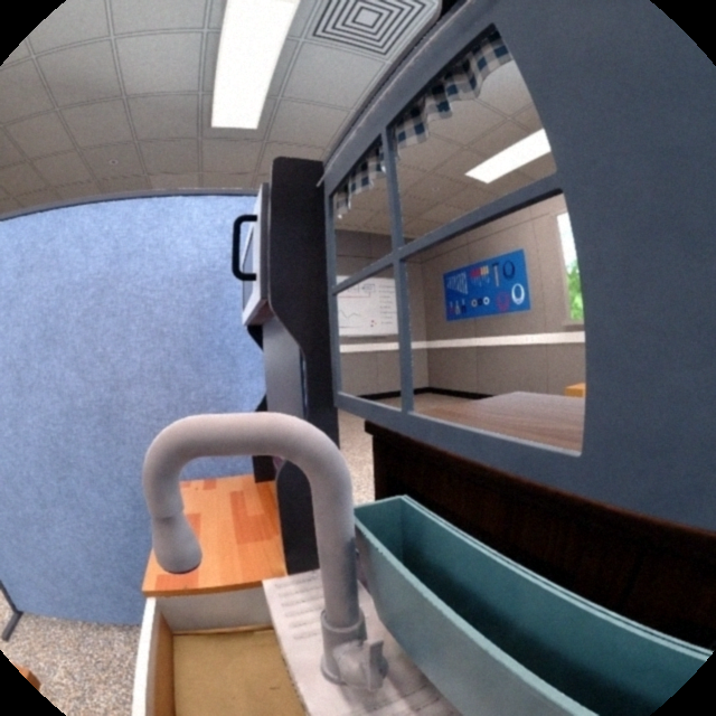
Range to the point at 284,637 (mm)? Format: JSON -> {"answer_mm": 225}
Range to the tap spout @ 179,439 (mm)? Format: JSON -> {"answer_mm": 158}
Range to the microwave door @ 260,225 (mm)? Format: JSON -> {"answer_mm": 338}
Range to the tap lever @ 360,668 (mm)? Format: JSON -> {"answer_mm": 148}
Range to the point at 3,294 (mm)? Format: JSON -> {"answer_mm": 433}
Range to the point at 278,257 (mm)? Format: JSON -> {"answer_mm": 332}
